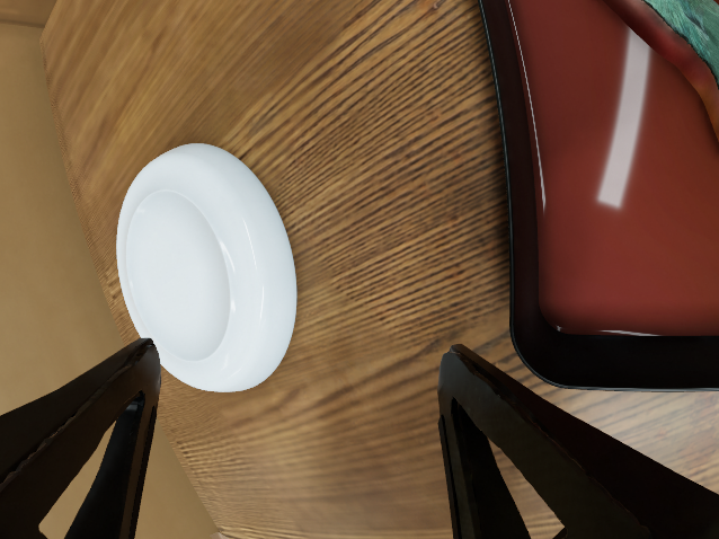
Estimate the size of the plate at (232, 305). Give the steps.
Physical size ~ 16.5 cm
Edge pixels: (176, 147), (237, 391)
Size in the image = sqrt((237 - 176)**2 + (391 - 147)**2) = 252 px
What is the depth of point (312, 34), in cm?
20.5
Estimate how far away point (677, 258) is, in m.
0.116
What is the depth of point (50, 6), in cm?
41.3
